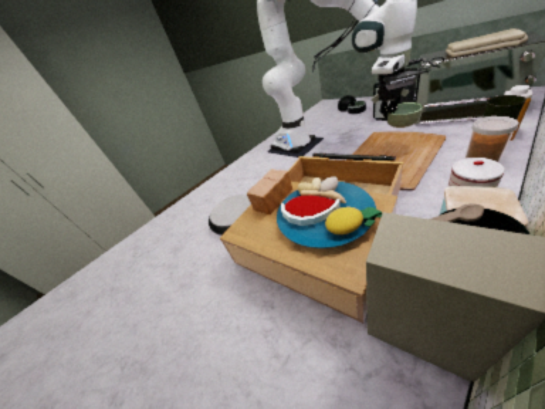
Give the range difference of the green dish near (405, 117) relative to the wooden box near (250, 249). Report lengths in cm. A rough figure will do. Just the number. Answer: 22
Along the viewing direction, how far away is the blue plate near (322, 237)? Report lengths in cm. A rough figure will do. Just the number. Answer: 53
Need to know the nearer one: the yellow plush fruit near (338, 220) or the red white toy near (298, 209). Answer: yellow plush fruit
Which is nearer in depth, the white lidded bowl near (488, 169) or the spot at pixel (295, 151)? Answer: white lidded bowl near (488, 169)
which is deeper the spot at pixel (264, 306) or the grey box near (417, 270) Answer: spot at pixel (264, 306)
